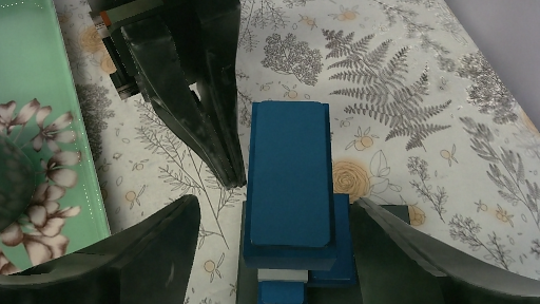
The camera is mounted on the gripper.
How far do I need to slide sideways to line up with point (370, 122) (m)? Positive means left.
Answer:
-0.086
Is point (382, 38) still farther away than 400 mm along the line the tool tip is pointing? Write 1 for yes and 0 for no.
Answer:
0
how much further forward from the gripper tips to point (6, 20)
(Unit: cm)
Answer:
28.6
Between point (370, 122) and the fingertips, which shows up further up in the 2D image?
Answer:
point (370, 122)
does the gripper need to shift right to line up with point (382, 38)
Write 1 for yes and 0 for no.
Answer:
1
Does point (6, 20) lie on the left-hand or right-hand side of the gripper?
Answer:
left
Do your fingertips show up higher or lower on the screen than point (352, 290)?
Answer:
higher
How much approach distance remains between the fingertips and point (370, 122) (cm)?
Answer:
17.0
